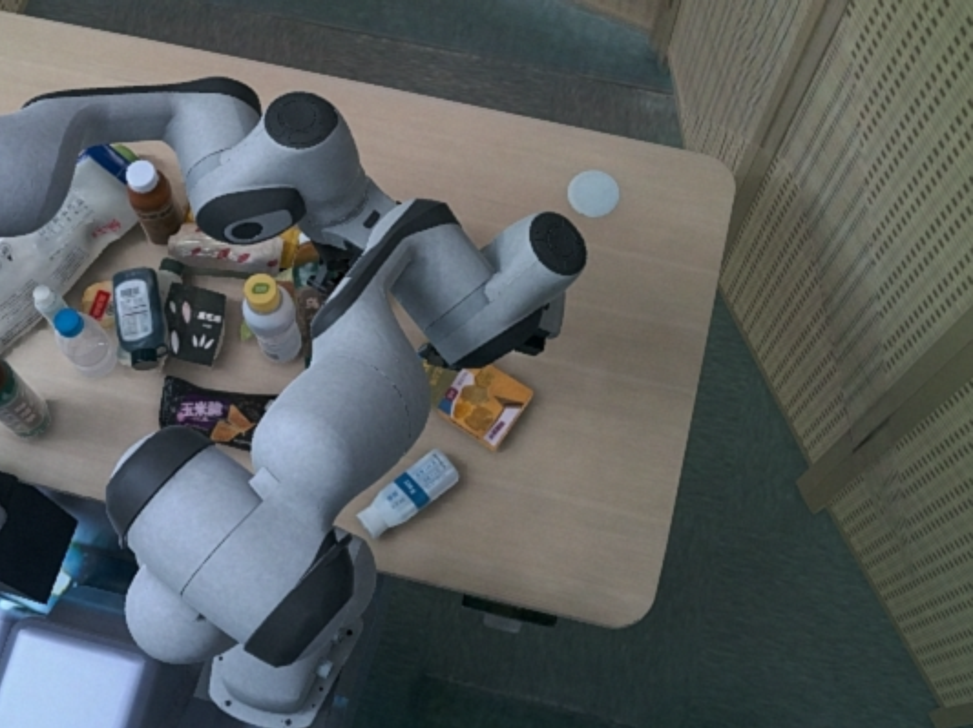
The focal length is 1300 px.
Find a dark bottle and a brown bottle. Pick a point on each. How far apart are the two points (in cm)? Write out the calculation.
Dark bottle: pixel (136, 331), depth ≈ 174.1 cm
Brown bottle: pixel (167, 214), depth ≈ 177.7 cm
Difference across the image ≈ 16.4 cm
Depth difference = 177.7 - 174.1 = 3.6 cm
Total distance = sqrt(difference across the image^2 + depth difference^2) = sqrt(16.4^2 + 3.6^2) = 16.8 cm
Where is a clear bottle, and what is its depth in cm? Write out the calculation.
Position in the image: (101, 356)
Opposite edges: (69, 360), (105, 333)
Size in pixels = sqrt((105 - 69)^2 + (360 - 333)^2) = 45 px
Real size ≈ 5.9 cm
Depth = focal length * real size / size in pixels = 1300 * 5.9 / 45 = 170.4 cm
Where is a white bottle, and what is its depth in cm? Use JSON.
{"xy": [271, 332], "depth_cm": 167.7}
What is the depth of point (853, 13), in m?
1.66
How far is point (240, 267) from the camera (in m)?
1.81
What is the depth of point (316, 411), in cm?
100.9
